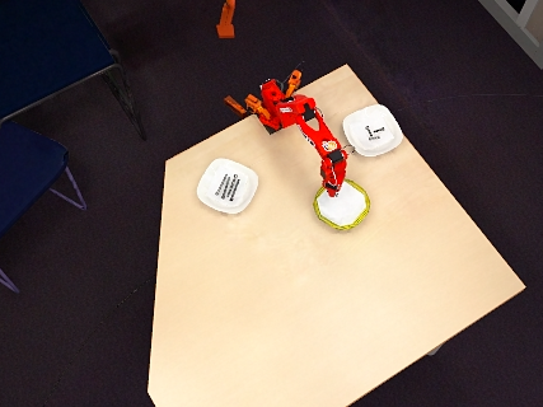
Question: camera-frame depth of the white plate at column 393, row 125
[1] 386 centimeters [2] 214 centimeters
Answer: [2]

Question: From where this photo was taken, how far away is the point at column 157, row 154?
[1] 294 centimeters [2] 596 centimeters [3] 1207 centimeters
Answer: [1]

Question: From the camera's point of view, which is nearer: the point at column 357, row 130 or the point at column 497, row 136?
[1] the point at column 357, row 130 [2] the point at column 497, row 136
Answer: [1]

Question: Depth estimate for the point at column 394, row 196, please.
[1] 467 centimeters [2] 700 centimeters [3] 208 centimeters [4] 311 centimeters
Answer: [3]

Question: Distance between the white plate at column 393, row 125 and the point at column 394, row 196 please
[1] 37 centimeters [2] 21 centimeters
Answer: [2]

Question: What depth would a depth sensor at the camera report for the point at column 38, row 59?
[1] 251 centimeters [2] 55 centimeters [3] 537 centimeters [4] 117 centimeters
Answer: [1]

